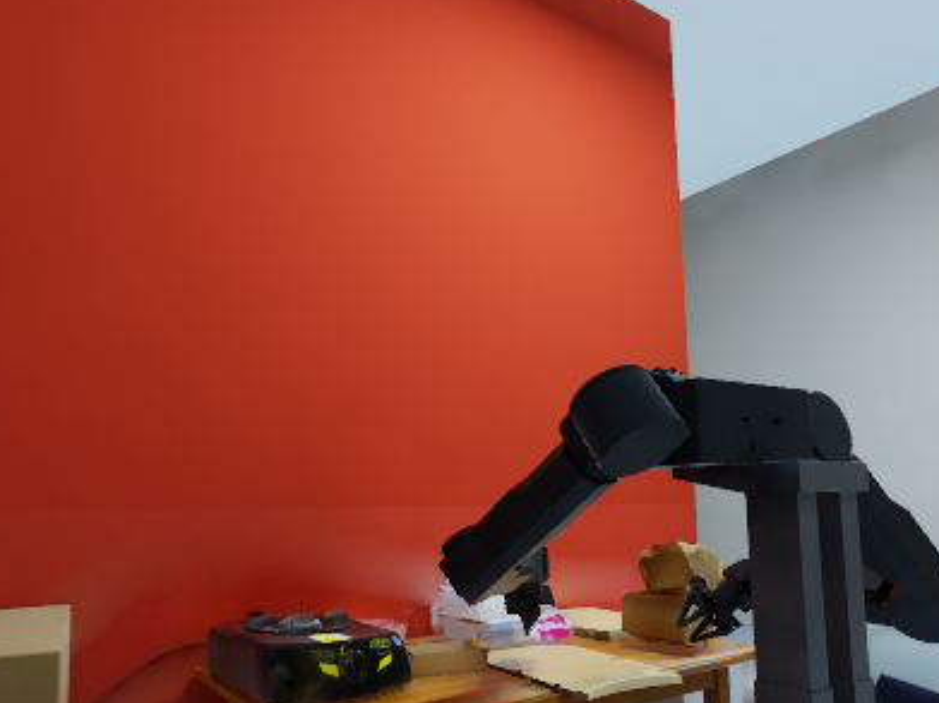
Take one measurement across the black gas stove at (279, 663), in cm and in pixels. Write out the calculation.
Real span ≈ 42.9 cm
Edges: (206, 663), (410, 663)
Span in pixels = 410 − 206 = 204 px
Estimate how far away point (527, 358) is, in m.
2.152
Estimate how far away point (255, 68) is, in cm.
174.1
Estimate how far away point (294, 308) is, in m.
1.742
